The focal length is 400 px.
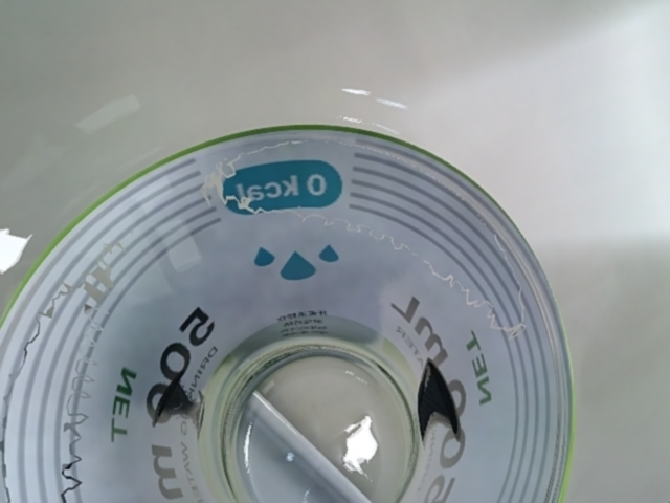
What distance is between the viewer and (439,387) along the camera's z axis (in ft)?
0.285

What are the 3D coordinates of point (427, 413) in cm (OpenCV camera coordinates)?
(2.3, 4.0, 9.8)

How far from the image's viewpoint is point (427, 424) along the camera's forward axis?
0.322 feet

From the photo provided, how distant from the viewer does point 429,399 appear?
0.314ft

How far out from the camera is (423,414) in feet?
0.334

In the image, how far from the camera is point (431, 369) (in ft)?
0.302

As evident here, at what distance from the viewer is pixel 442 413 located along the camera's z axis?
0.285 feet

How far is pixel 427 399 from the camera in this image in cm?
9.8

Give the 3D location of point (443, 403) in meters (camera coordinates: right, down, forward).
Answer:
(0.023, 0.033, 0.086)

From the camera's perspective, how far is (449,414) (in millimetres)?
81

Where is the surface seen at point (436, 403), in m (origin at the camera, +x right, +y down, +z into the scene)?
(0.023, 0.035, 0.091)

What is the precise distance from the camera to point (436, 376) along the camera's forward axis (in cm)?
8.9
